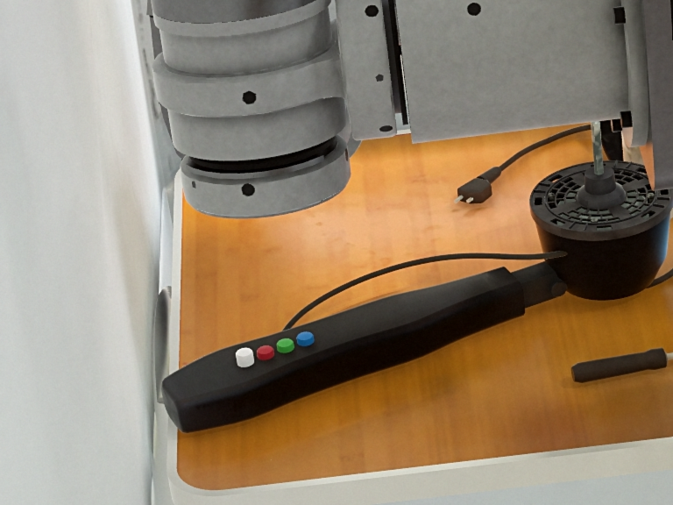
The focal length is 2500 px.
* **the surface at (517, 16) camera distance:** 1.45m
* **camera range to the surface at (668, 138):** 1.46m
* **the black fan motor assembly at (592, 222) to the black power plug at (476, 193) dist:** 0.24m
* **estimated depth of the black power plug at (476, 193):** 2.41m
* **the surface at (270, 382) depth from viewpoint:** 2.13m
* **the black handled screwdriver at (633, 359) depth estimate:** 2.13m
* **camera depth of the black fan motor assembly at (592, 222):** 2.19m
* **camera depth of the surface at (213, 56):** 1.46m
